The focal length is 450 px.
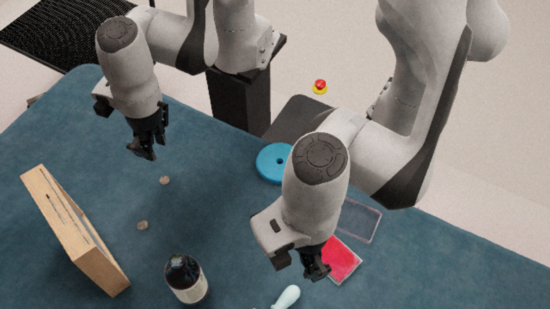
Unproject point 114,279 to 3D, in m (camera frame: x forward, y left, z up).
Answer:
(0.894, 0.317, -0.247)

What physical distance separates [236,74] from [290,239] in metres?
0.727

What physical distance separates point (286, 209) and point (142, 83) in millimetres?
361

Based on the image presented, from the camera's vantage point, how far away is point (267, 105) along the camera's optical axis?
1.507 m

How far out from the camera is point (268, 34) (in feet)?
4.273

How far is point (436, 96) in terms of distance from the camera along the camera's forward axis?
1.845 ft

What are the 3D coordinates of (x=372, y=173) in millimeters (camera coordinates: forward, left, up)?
(601, -130, -26)

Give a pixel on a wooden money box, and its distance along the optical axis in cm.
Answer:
(37,178), 84.9 cm

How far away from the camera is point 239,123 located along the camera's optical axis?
1445mm

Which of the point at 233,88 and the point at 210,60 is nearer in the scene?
the point at 210,60

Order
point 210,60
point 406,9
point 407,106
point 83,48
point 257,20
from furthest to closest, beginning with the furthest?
1. point 83,48
2. point 257,20
3. point 407,106
4. point 210,60
5. point 406,9

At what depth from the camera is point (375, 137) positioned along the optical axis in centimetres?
60.8

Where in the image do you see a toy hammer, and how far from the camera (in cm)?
[291, 296], 91.3 cm

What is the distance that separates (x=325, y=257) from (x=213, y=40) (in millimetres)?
509

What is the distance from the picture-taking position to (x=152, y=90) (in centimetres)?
83.1

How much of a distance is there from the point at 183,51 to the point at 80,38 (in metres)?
1.153

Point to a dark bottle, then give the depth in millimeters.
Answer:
[195,292], 860 millimeters

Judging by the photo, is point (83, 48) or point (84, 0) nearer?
point (83, 48)

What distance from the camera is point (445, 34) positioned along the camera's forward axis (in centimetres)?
53.7

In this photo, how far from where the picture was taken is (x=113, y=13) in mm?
1828
